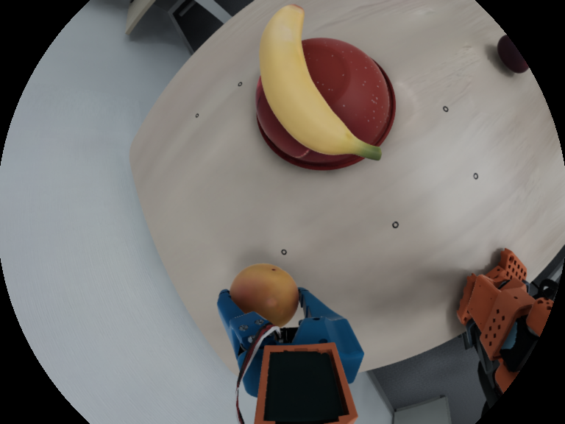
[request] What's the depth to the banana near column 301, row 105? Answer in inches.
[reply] Around 4.5 inches
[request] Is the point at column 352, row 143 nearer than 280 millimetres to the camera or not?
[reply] Yep
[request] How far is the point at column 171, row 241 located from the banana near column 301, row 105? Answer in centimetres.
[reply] Around 32.8 centimetres
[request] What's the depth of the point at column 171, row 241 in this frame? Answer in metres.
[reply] Around 0.326 metres
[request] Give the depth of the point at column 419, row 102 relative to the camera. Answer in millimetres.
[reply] Around 152 millimetres
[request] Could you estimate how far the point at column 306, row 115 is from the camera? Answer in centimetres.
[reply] Around 11.7 centimetres
